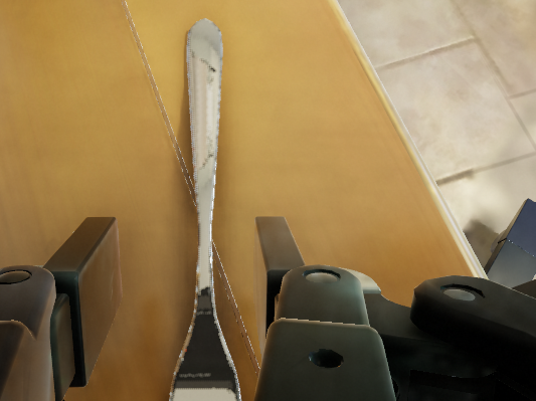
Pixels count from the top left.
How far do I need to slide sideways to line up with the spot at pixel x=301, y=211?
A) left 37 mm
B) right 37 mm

B) right 37 mm

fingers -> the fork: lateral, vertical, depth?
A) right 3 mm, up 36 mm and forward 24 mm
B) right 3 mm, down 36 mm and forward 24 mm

B) right 3 mm, down 36 mm and forward 24 mm

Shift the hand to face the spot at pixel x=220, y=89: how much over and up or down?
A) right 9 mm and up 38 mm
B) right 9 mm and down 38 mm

A) right 9 mm and up 38 mm

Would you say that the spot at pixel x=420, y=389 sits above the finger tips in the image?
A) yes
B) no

B) no

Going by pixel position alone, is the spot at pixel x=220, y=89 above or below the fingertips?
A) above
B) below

A) above

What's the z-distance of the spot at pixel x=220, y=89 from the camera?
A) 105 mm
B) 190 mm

B) 190 mm

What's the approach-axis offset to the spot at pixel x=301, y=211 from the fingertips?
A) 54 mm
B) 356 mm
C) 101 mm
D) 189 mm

A) 54 mm

